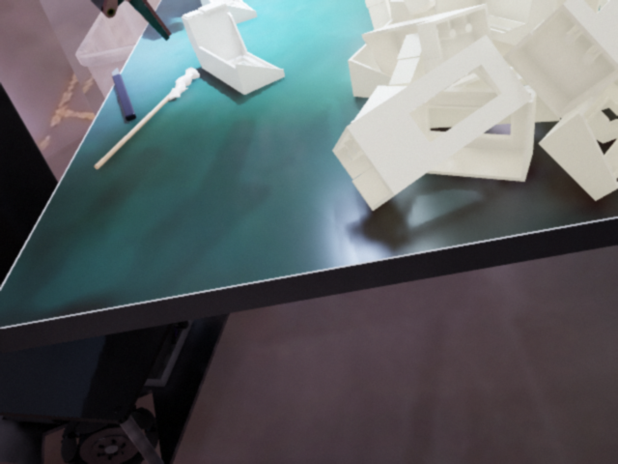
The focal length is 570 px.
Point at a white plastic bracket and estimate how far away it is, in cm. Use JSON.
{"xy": [575, 40], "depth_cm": 30.9}
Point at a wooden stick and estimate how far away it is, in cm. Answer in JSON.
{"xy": [188, 78], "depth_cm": 58.3}
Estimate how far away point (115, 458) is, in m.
1.071
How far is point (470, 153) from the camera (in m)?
0.389
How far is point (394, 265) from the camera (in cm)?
33.7
